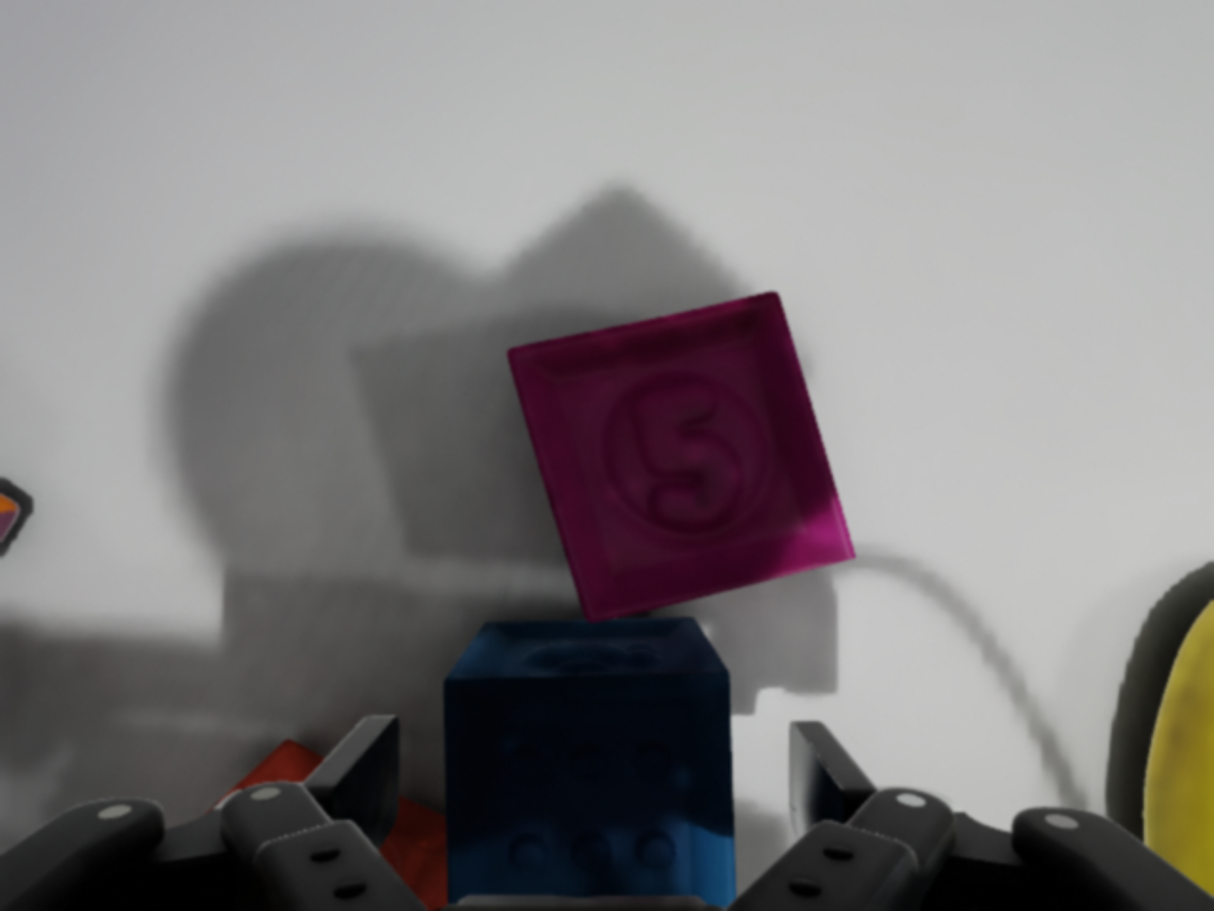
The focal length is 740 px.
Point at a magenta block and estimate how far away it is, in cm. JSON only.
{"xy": [672, 483], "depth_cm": 14.6}
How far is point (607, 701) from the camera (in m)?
0.144
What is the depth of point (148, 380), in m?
0.194
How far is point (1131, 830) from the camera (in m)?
0.196
